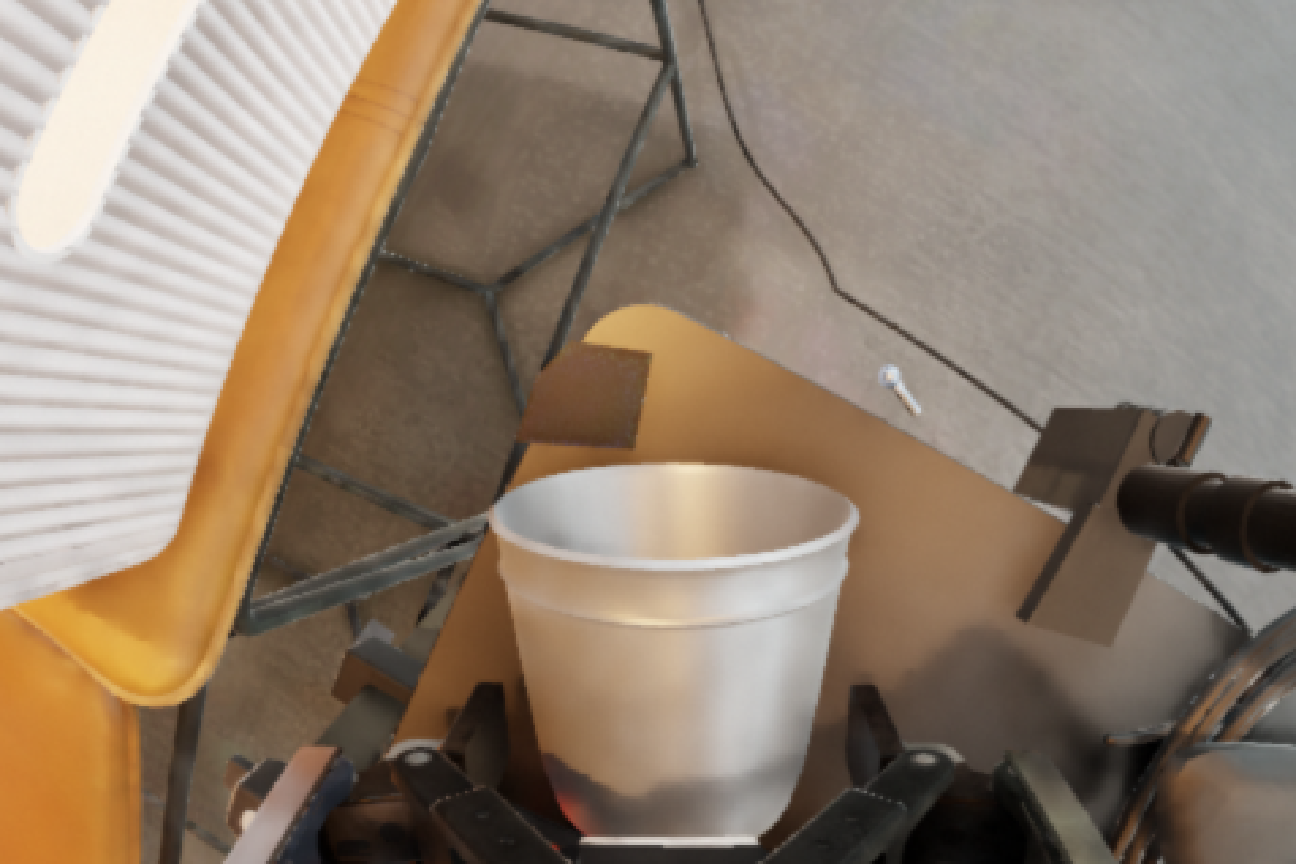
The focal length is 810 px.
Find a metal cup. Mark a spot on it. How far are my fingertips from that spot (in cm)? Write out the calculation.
Where the fingertips would meet: pixel (676, 704), depth ≈ 20.2 cm
Metal cup: pixel (672, 612), depth ≈ 13.7 cm
Forward = object depth − fingertip depth = 13.7 − 20.2 = -6.5 cm
Right of the fingertips ≈ 0.1 cm
Down from the fingertips ≈ -3.6 cm
Total distance = √(forward² + right² + down²) = √((-6.5)² + 0.1² + (-3.6)²) = 7.4 cm
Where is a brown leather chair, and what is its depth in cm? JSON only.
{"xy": [294, 346], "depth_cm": 25.0}
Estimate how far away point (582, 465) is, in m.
0.21
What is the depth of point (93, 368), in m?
0.15
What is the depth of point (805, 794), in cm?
21.6
